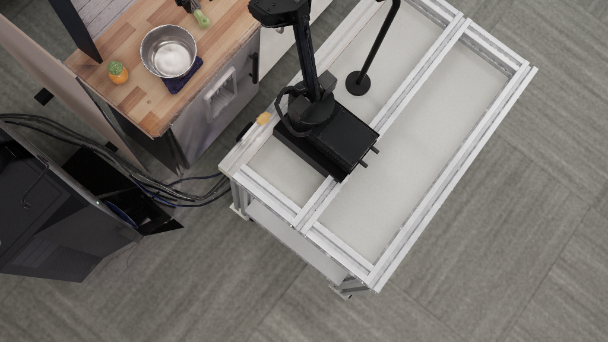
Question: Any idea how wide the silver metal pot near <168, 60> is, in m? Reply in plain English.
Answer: Just about 0.11 m.

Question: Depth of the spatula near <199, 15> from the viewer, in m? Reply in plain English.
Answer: The camera is 1.21 m from the spatula near <199, 15>.

